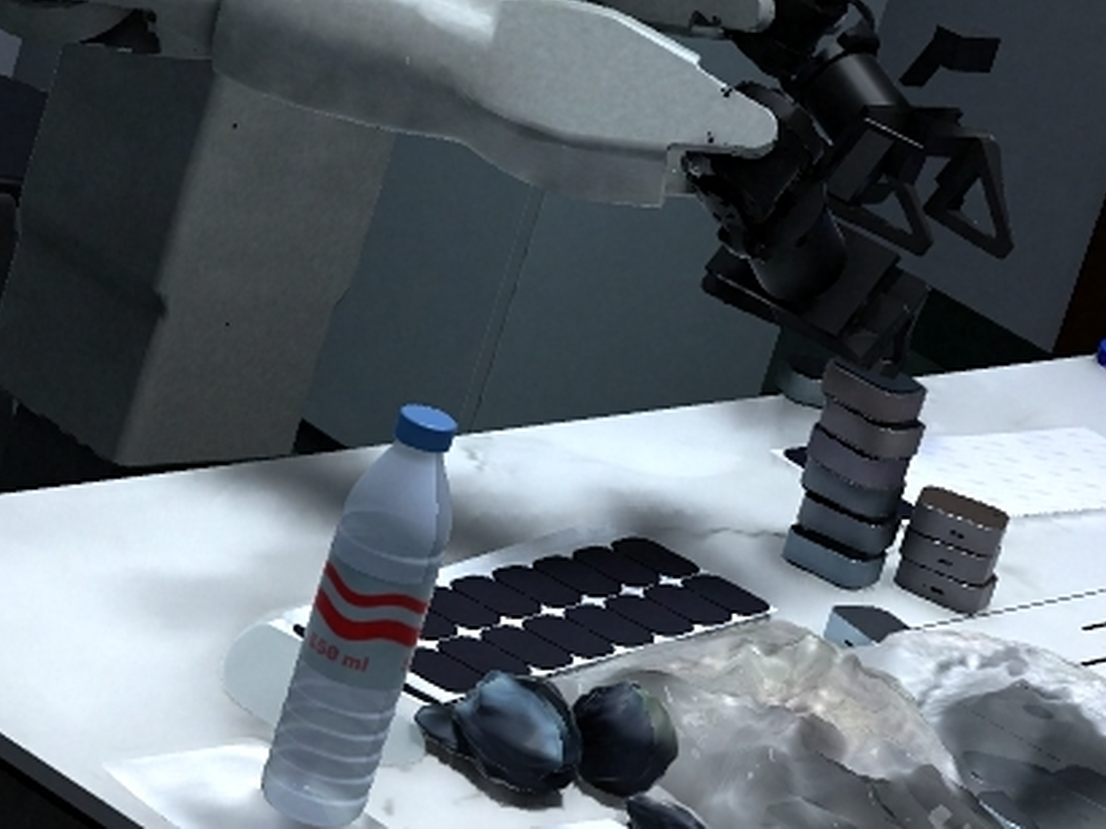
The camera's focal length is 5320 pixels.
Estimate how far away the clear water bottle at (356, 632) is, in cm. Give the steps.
Actual size ≈ 5.5 cm
Endpoints: (310, 618), (414, 650)
Apparent size = √((414 − 310)² + (650 − 618)²) = 109 px
Distance = focal length × actual size / apparent size = 5320 × 5.5 / 109 = 268.4 cm
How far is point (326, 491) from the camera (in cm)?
319.6
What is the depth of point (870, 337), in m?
3.18
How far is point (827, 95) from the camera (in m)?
3.52
